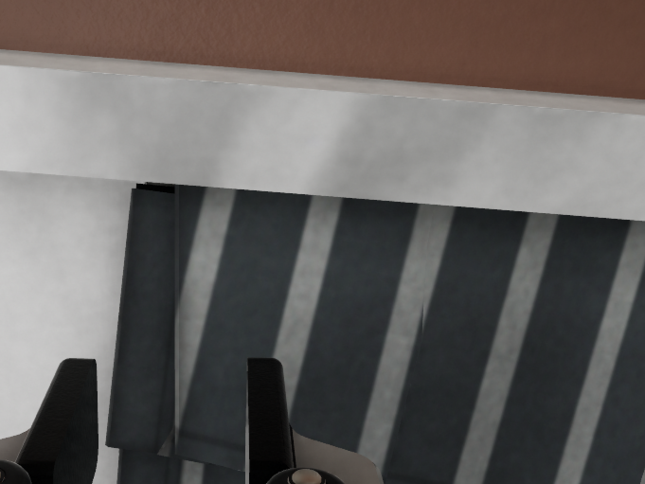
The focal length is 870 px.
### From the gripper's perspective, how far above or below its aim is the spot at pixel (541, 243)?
up 1.2 centimetres

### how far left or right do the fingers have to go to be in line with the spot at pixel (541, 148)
right 7.1 centimetres

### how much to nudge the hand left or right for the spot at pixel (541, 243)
right 8.8 centimetres

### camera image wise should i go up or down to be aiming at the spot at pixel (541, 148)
up

